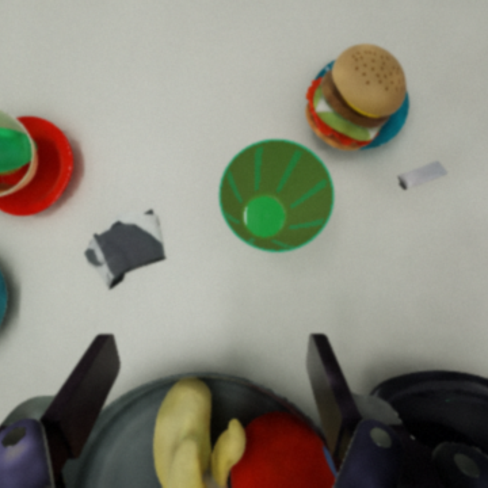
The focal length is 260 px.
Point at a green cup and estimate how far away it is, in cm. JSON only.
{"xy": [292, 179], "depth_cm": 21.9}
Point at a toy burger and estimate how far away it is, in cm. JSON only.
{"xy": [344, 113], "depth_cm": 21.0}
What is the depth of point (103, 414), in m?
0.210
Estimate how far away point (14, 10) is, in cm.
27.7
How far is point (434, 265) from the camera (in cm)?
25.4
